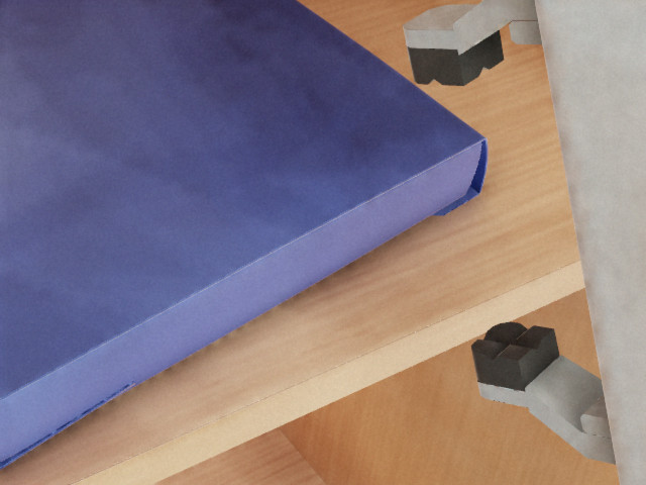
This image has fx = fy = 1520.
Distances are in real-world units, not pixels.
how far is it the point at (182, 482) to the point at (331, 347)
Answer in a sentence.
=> The 3D distance between the point at (182, 482) and the point at (331, 347) comes to 19.4 in.
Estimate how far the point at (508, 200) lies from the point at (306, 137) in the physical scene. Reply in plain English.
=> Straight-line distance, the point at (306, 137) to the point at (508, 200): 3.7 in.
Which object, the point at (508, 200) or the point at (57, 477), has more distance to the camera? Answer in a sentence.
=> Comparing the point at (57, 477) and the point at (508, 200), the more distant object is the point at (508, 200).
